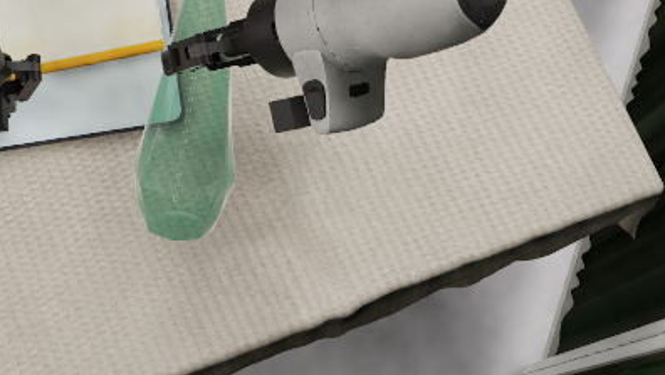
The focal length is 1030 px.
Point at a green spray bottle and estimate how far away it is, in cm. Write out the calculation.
Location: (172, 163)
Edges: (136, 153), (233, 153)
Size in the image = 233 - 136 = 97 px
Real size ≈ 8.9 cm
Depth = focal length · real size / size in the image = 1030 · 8.9 / 97 = 94.5 cm
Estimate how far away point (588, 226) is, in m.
1.175
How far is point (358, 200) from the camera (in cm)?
109.1
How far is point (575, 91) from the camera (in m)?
1.160
